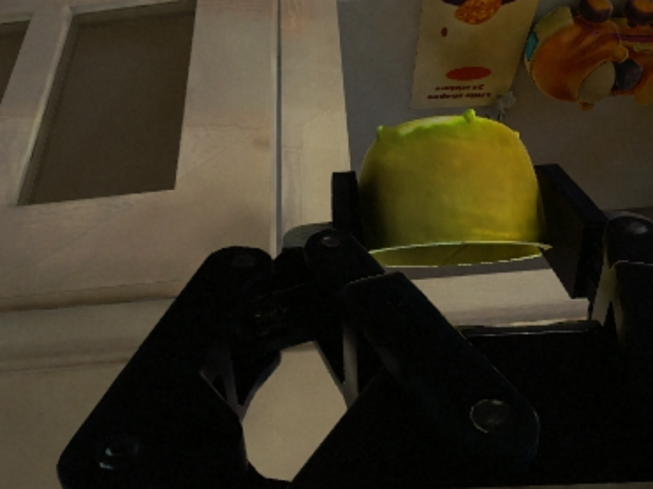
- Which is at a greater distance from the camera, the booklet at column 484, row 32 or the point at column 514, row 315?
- the booklet at column 484, row 32
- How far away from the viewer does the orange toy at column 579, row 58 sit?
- 47.5 centimetres
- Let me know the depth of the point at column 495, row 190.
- 14.1 centimetres
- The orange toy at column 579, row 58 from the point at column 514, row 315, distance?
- 28.7 centimetres
